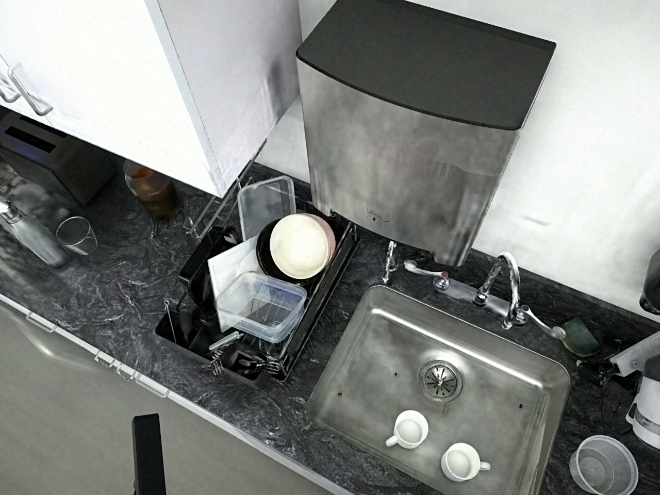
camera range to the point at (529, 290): 4.0 ft
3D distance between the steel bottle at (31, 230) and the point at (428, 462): 3.7 ft
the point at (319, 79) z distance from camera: 2.3 ft
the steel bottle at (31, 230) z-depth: 4.0 ft
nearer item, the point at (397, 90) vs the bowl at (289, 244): The point at (397, 90)
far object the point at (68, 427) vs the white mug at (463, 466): The point at (68, 427)
